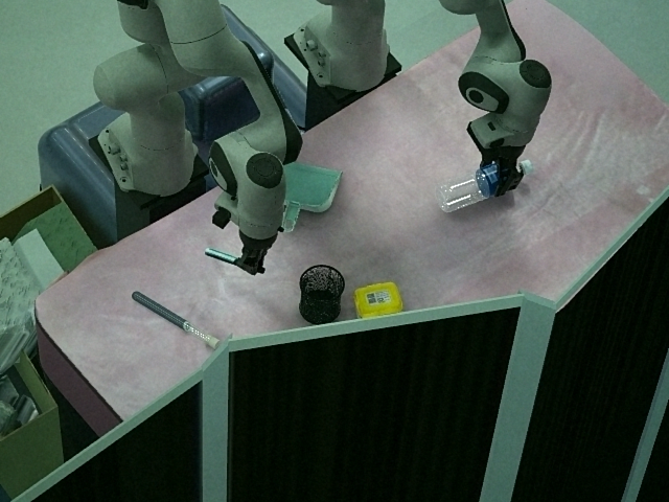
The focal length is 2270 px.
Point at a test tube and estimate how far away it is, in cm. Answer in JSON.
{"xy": [158, 311], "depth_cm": 452.9}
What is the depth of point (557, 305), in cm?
339.9
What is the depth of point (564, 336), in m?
3.516
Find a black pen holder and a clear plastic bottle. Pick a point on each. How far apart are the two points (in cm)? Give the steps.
Black pen holder: at (327, 304), depth ≈ 448.7 cm
Clear plastic bottle: at (479, 190), depth ≈ 467.4 cm
Difference across the image ≈ 38.8 cm
Depth difference = 467.4 - 448.7 = 18.7 cm
Distance = √(difference across the image² + depth difference²) = √(38.8² + 18.7²) = 43.1 cm
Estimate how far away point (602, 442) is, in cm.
424.1
